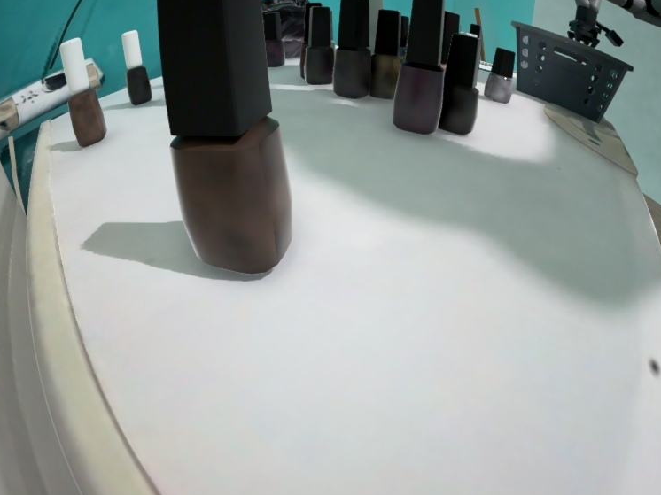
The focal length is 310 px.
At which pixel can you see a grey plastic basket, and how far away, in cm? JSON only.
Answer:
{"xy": [561, 75], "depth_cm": 30.8}

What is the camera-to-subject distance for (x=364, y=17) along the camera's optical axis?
0.629 ft

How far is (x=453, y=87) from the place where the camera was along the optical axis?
164mm

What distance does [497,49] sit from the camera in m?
0.250

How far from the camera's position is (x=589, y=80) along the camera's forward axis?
11.04 inches

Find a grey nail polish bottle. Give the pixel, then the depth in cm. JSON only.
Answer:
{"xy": [497, 88], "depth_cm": 26.7}

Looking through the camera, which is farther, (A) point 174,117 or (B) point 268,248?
(B) point 268,248

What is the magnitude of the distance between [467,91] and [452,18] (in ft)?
0.218

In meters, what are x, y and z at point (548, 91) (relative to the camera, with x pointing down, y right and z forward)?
(-0.234, 0.326, 0.339)

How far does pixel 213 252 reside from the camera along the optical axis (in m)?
0.081

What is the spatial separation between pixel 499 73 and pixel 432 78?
0.185 meters

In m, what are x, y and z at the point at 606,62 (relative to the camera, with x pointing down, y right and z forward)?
(-0.255, 0.378, 0.245)

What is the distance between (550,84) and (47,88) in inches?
30.17

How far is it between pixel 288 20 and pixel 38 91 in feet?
1.357

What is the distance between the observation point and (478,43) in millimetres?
143

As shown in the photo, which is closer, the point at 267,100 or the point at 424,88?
the point at 267,100

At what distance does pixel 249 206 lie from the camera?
70 millimetres

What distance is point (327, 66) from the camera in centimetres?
26.0

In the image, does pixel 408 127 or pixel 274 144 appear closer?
pixel 274 144
